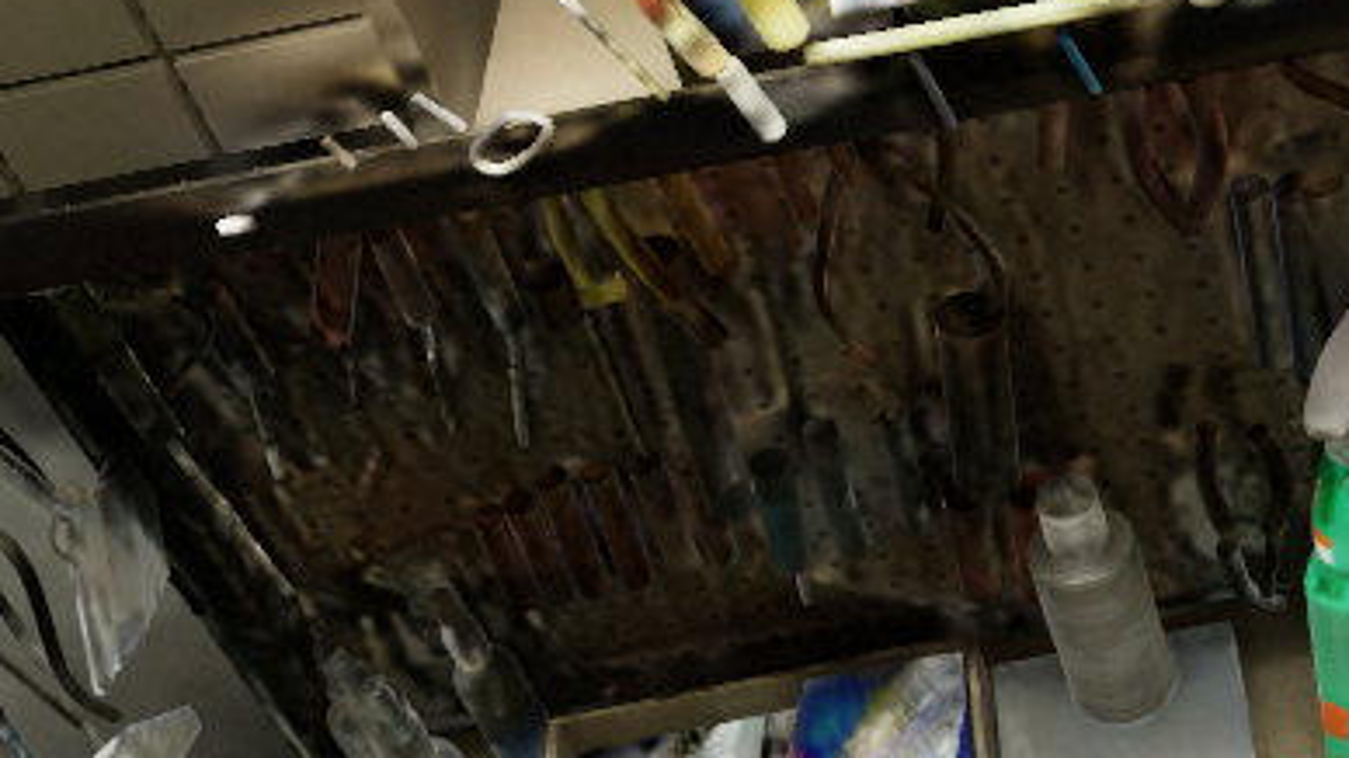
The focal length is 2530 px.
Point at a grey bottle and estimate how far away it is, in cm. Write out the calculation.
Position in the image: (1114, 658)
Edges: (1050, 634), (1153, 604)
Span in the image = √((1153 - 1050)² + (634 - 604)²) = 107 px
Real span ≈ 5.5 cm
Depth = focal length · real span / span in the image = 2530 · 5.5 / 107 = 130.0 cm
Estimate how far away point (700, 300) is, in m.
1.227
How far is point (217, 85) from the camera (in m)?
0.873
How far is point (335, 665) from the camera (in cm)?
136.0
